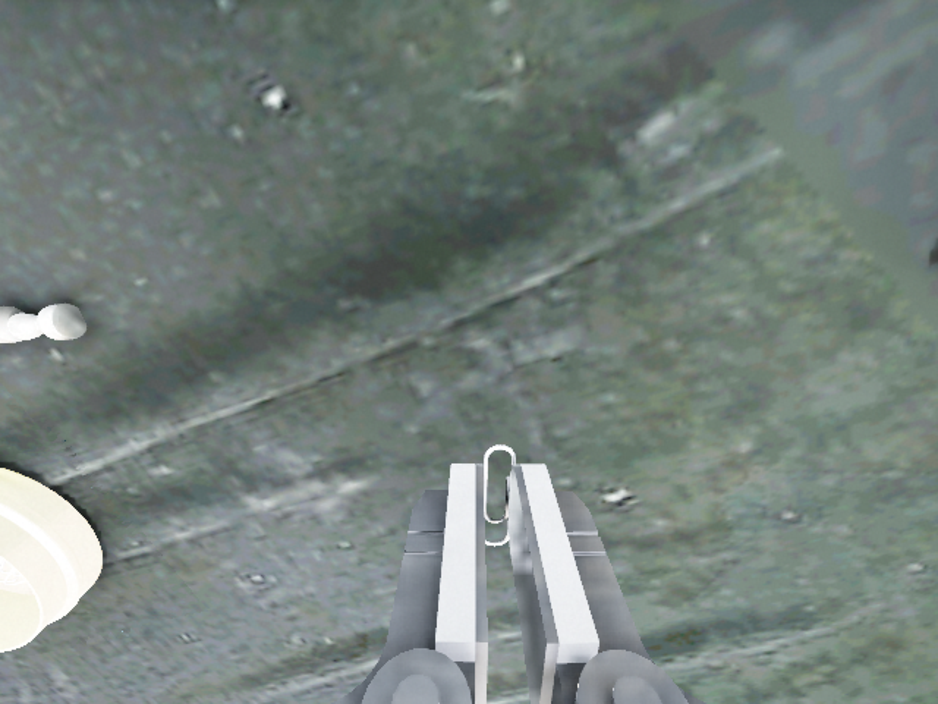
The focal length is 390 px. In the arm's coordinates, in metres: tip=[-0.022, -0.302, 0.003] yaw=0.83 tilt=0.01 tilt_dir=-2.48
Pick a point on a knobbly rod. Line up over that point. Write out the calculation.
Knobbly rod: at (10, 326)
Where the gripper would land: (488, 391)
Gap right in the image ≈ -0.143 m
Gap up in the image ≈ 0.025 m
Image right, in the arm's axes = (cos(yaw), sin(yaw)) = (cos(0.83), sin(0.83)) = (0.675, 0.738)
Image up, in the arm's axes = (-sin(yaw), cos(yaw)) = (-0.738, 0.675)
Move = gap right · image right + gap up · image up = -0.143 · (0.675, 0.738) + 0.025 · (-0.738, 0.675) = (-0.115, -0.089) m
Goal = tip + move = (-0.022, -0.302) + (-0.115, -0.089) = (-0.137, -0.391) m
Distance to move = √((-0.115)² + (-0.089)²) = 0.145 m
Already lined up (within 0.02 m)? 0.145 ≥ 0.02, so no
